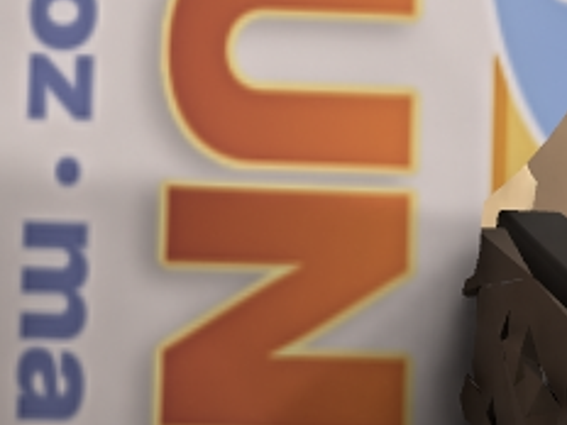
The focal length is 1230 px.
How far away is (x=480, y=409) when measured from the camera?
0.246ft

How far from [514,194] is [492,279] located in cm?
14.6

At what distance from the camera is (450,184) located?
0.256ft

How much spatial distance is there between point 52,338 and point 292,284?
0.050 ft

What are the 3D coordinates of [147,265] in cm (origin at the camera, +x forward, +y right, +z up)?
(7.5, -0.8, -0.3)

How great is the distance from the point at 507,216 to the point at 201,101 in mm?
21

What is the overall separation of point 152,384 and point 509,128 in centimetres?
2.7

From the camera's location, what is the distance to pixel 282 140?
3.04 inches

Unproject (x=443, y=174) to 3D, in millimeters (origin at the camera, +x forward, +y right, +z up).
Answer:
(78, 10, 2)

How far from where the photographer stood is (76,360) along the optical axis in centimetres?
7.4

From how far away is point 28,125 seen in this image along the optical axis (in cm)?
7.5

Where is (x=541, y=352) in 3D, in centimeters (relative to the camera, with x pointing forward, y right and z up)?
(6.5, 1.3, -0.7)

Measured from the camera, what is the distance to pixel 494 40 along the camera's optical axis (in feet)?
0.260

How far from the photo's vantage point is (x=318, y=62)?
0.078 meters

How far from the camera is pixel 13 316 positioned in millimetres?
74

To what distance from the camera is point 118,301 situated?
0.075m
